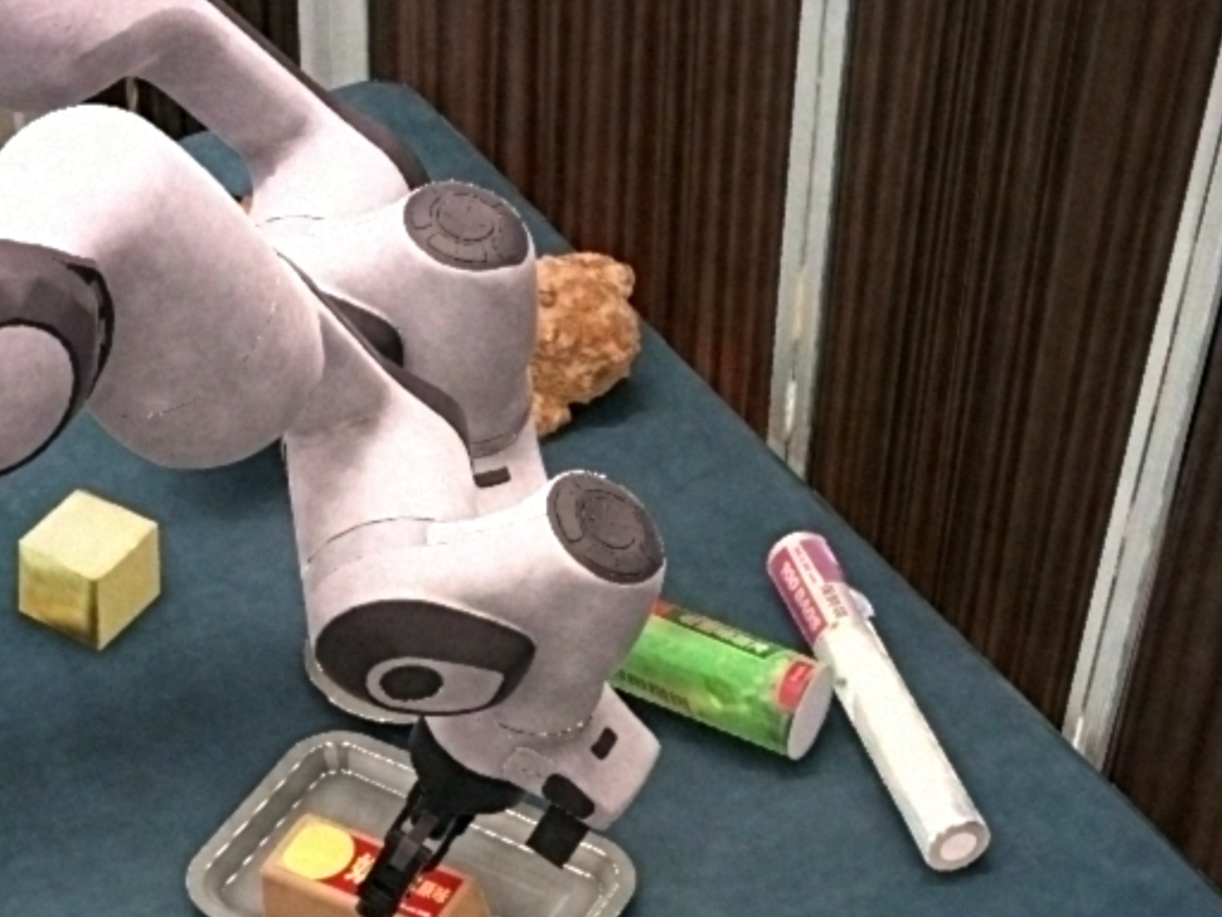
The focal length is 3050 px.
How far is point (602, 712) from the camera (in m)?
1.66
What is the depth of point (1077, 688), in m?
2.06
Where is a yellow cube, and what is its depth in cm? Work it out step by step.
Pixel: (84, 588)
Endpoints: (26, 536), (152, 599)
Span in pixels = sqrt((152 - 26)**2 + (599 - 536)**2) = 141 px
Physical span ~ 9.7 cm
Depth = focal length * physical span / span in pixels = 3050 * 9.7 / 141 = 209.8 cm
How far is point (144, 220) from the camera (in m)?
1.26
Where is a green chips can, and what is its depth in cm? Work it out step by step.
Pixel: (721, 665)
Endpoints: (697, 720), (733, 628)
Span in pixels = sqrt((733 - 697)**2 + (720 - 628)**2) = 99 px
Physical span ~ 6.4 cm
Depth = focal length * physical span / span in pixels = 3050 * 6.4 / 99 = 197.2 cm
